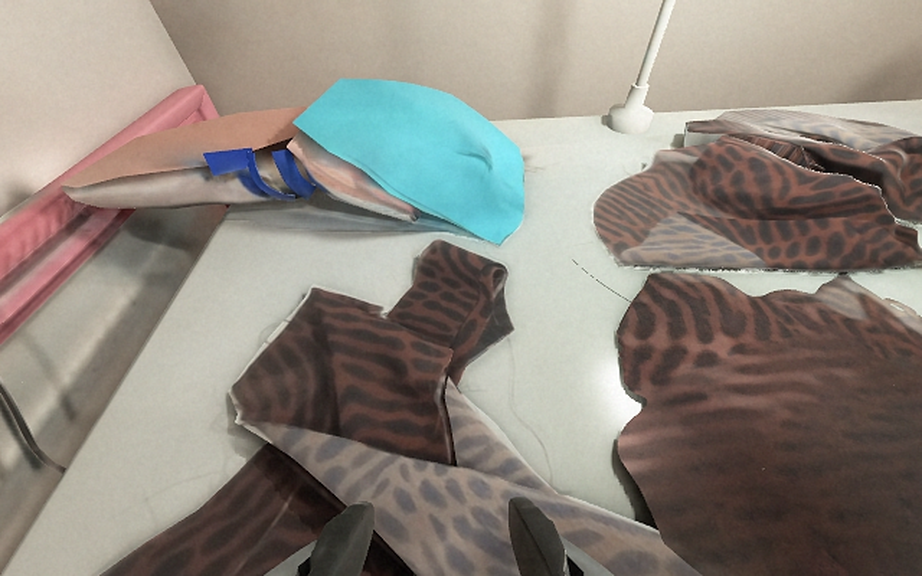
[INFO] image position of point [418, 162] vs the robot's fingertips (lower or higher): higher
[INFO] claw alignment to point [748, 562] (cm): right by 11.3; down by 4.7
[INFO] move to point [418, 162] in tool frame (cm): left by 2.6; up by 12.6; forward by 18.5
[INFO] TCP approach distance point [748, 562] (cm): 3.4
